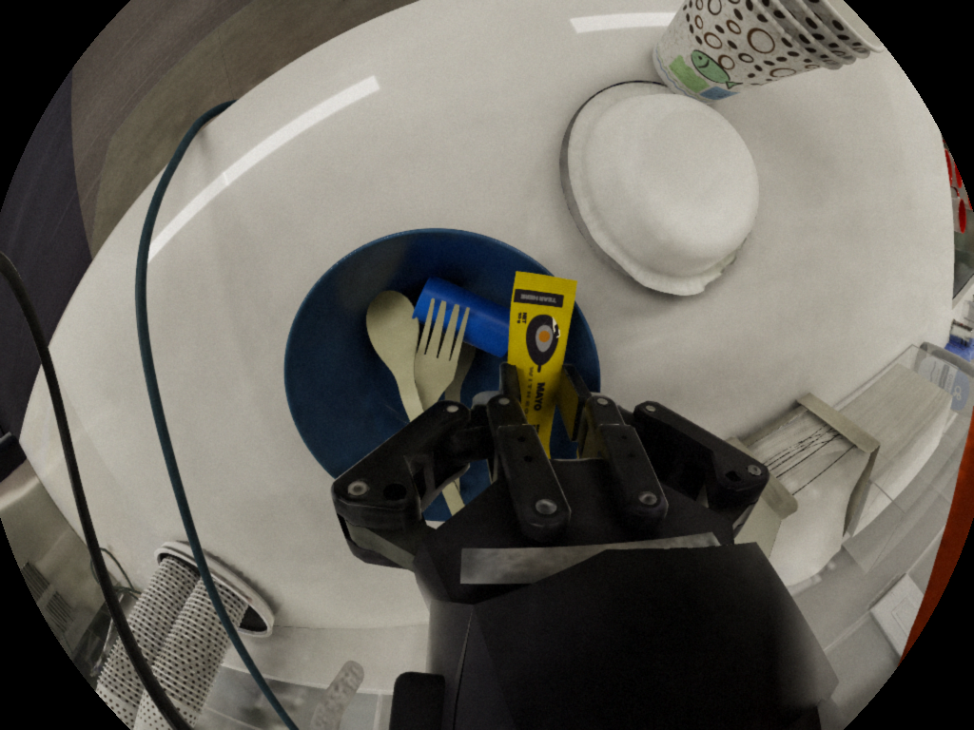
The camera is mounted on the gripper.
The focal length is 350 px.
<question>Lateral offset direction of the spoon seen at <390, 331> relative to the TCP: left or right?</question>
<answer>Left</answer>
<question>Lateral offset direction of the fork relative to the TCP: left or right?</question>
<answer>Left</answer>
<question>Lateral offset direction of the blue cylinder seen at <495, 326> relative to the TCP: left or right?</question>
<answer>Left</answer>
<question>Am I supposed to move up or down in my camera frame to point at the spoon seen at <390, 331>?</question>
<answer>Up</answer>
